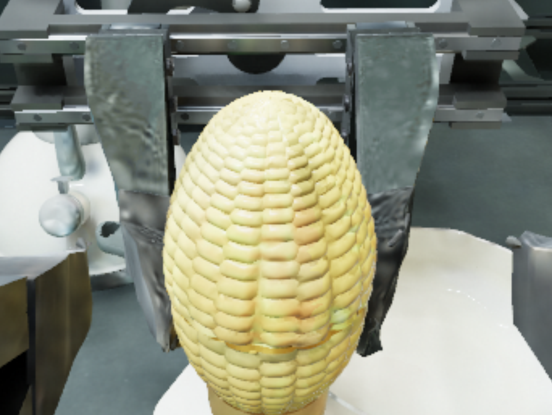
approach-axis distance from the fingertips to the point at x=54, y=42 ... 10 centimetres
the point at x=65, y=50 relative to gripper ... left: 6 centimetres, then up: 1 centimetre, then forward: 10 centimetres
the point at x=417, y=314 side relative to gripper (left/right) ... right
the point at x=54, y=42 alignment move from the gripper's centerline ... left: 6 centimetres, then up: 2 centimetres
